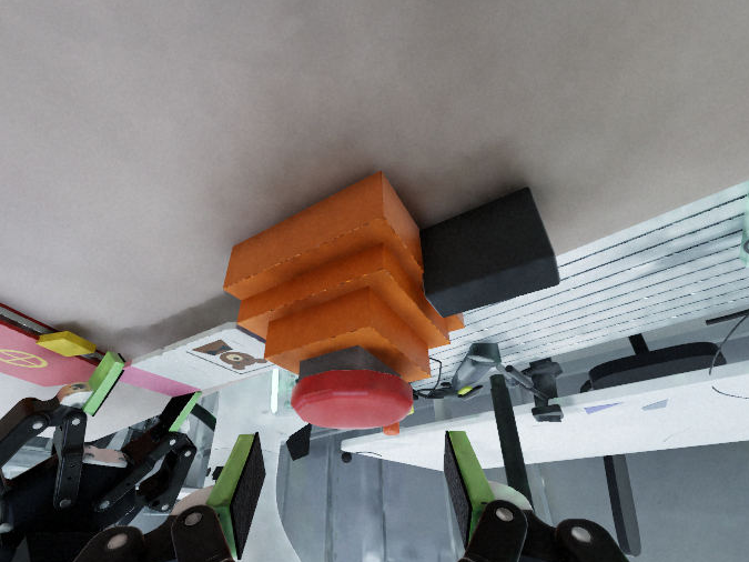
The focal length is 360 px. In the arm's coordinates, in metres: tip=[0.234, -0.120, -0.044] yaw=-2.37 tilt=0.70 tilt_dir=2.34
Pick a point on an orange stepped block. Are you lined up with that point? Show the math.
Orange stepped block: at (403, 300)
Where the gripper would land if lowered vertically: (354, 414)
Gap right in the image ≈ 0.023 m
Gap up in the image ≈ 0.026 m
Image right, in the arm's axes = (cos(yaw), sin(yaw)) = (cos(-2.37), sin(-2.37)) = (-0.717, -0.697)
Image up, in the arm's axes = (-sin(yaw), cos(yaw)) = (0.697, -0.717)
Move = gap right · image right + gap up · image up = 0.023 · (-0.717, -0.697) + 0.026 · (0.697, -0.717) = (0.002, -0.035) m
Target = tip + move = (0.234, -0.120) + (0.002, -0.035) = (0.236, -0.155) m
Distance to move = √(0.002² + (-0.035)²) = 0.035 m
Lined up (within 0.02 m)? 0.035 ≥ 0.02, so no
